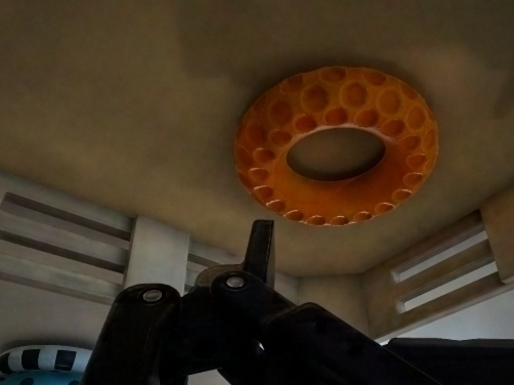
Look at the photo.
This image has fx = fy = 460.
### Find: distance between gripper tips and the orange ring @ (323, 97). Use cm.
Roughly 5.4 centimetres

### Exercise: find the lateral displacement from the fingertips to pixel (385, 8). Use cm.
Left by 0.4 centimetres

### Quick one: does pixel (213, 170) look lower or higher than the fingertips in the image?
Higher

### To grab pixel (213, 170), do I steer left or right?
Left

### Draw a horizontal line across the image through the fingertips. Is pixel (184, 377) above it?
No

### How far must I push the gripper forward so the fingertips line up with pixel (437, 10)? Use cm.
Roughly 2.8 centimetres

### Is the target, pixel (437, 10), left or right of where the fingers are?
Right

